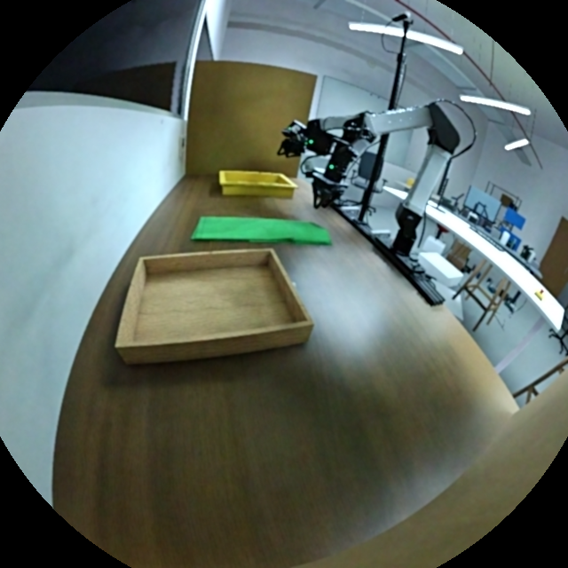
For the tub seen at [282, 187] and the box seen at [216, 292], whose distance to the camera is larger? The tub
For the surface at [356, 280] and the surface at [344, 517], whose distance to the camera is larger? The surface at [356, 280]
For the surface at [169, 429] and the surface at [439, 314], whose distance to the camera is larger? The surface at [439, 314]
For the surface at [475, 439] and the surface at [454, 340], whose distance to the camera is larger? The surface at [454, 340]
